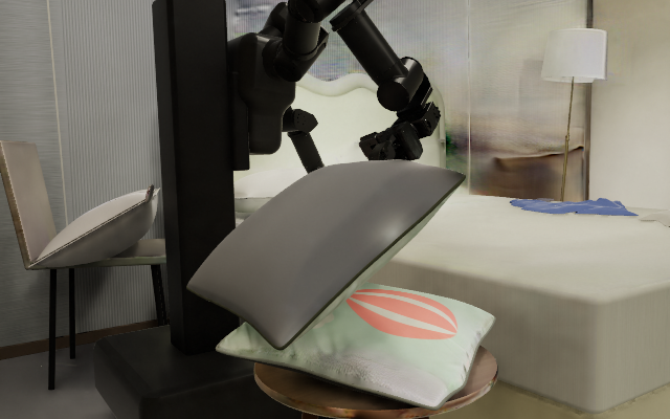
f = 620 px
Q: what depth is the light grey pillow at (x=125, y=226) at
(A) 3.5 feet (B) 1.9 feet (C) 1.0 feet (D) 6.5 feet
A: D
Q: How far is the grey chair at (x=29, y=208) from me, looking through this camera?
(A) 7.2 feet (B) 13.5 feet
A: A
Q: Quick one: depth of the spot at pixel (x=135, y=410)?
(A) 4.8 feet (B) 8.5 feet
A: A
